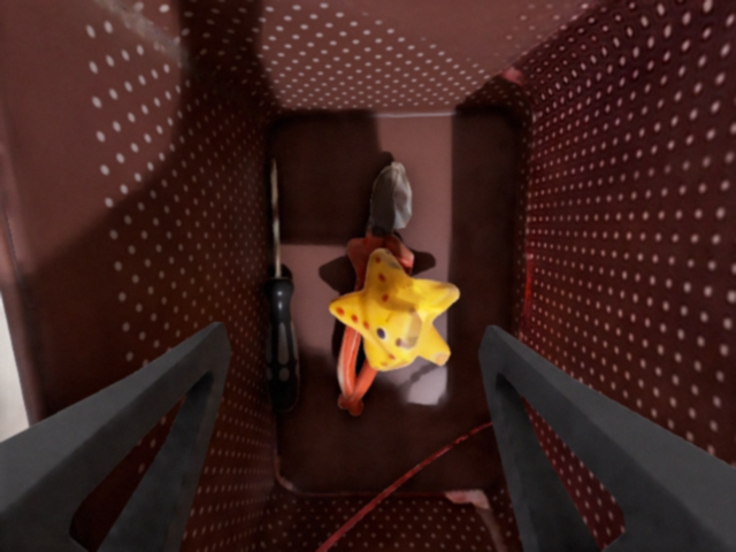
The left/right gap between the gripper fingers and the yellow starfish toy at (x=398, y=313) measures 2.0 cm to the right.
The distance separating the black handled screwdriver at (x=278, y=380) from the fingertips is 11.7 cm.
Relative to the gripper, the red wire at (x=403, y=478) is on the right.
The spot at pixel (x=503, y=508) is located 18.9 cm from the end effector's fingertips.
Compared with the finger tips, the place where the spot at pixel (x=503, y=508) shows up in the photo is lower.
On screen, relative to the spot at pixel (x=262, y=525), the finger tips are higher.
